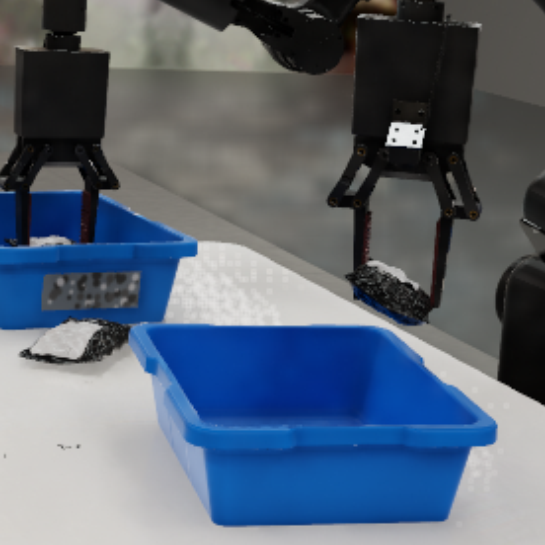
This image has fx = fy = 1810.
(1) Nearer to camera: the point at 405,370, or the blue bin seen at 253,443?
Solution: blue bin seen at 253,443
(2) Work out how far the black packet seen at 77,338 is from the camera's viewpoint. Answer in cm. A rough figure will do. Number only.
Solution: 169
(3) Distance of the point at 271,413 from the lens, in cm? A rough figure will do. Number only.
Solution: 154
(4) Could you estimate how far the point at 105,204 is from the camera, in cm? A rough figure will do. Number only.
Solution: 205
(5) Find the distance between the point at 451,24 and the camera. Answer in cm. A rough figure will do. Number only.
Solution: 141
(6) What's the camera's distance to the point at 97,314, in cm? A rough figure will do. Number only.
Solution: 183
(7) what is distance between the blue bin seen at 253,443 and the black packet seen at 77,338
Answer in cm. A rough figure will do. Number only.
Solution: 48
